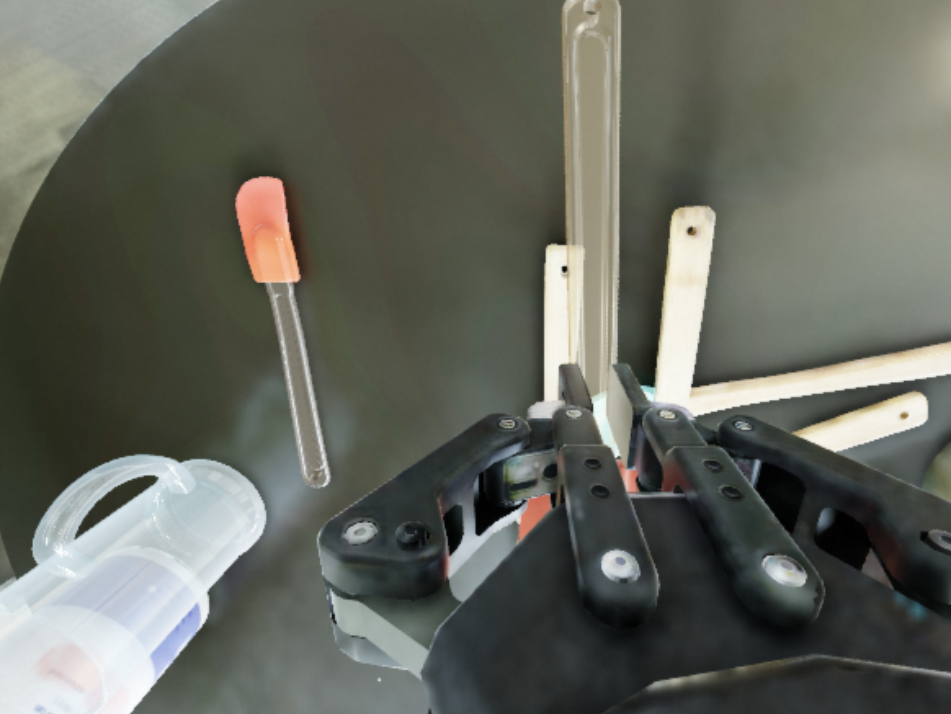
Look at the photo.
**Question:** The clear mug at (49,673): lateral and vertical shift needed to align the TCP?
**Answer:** 32.9 cm left, 22.5 cm down.

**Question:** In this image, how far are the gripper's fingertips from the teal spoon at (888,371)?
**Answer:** 25.9 cm.

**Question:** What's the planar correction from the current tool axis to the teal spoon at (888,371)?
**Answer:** 22.0 cm right, 5.0 cm down.

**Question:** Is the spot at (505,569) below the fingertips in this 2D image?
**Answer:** Yes.

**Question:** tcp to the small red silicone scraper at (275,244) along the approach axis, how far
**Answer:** 16.6 cm.

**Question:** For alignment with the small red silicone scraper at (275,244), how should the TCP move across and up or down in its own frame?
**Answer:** 19.2 cm left, 2.8 cm up.

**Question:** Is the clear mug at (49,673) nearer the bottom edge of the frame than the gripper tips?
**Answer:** Yes.

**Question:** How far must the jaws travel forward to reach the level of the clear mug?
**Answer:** 4.5 cm.

